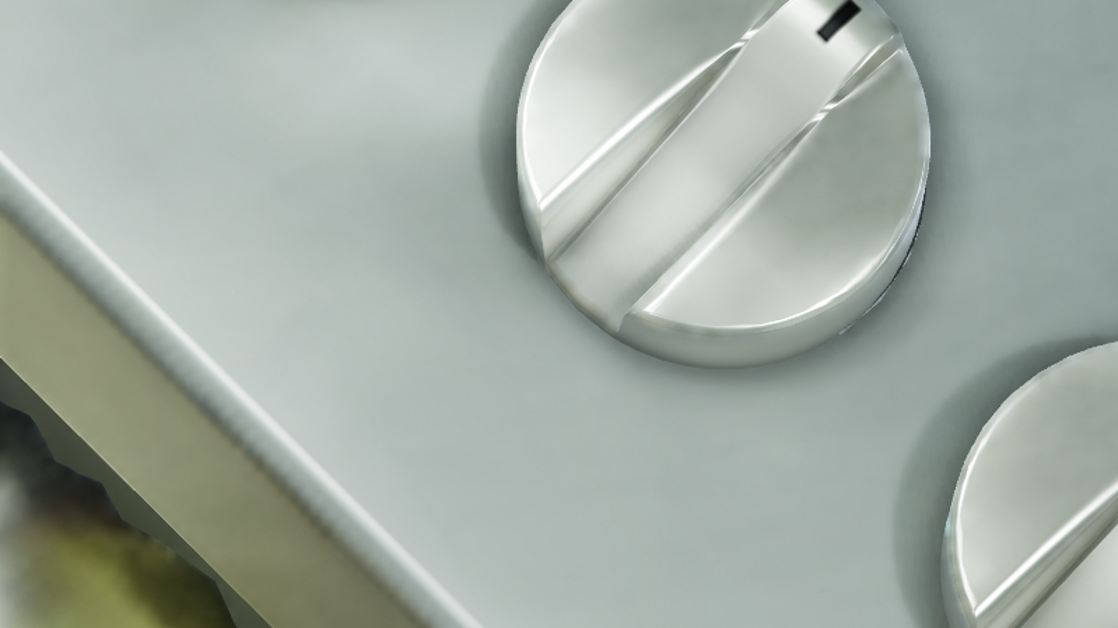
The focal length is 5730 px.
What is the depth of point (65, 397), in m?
0.765
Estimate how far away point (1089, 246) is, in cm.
74.2
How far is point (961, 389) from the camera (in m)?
0.737
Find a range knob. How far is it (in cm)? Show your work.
Position in the image: (714, 79)
Edges: (516, 155), (930, 155)
Size in pixels = 930 − 516 = 414 px
Real size ≈ 5.2 cm
Distance from the camera = focal length × real size / size in pixels = 5730 × 5.2 / 414 = 72.0 cm
